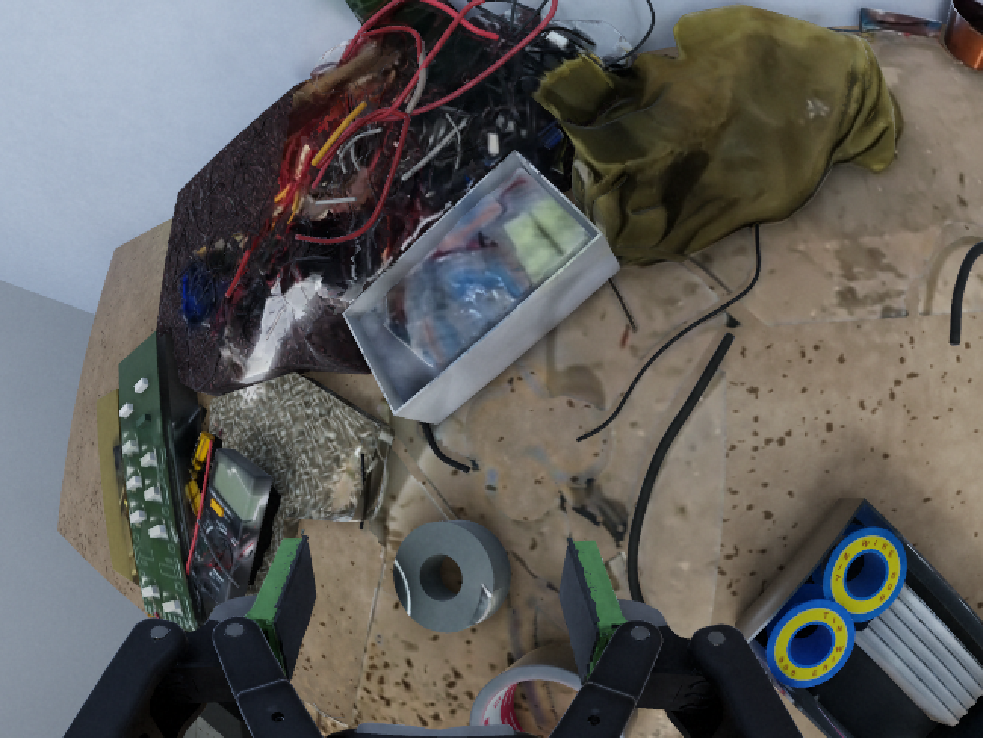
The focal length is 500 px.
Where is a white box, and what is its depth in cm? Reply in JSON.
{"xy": [589, 263], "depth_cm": 30.4}
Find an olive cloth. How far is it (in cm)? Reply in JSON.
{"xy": [714, 108], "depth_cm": 25.7}
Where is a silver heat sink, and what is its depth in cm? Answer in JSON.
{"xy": [882, 638], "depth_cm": 14.6}
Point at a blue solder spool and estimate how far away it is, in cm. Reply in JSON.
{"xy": [784, 652], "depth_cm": 16.7}
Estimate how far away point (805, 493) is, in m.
0.22
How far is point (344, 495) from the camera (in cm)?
40.7
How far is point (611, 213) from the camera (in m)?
0.28
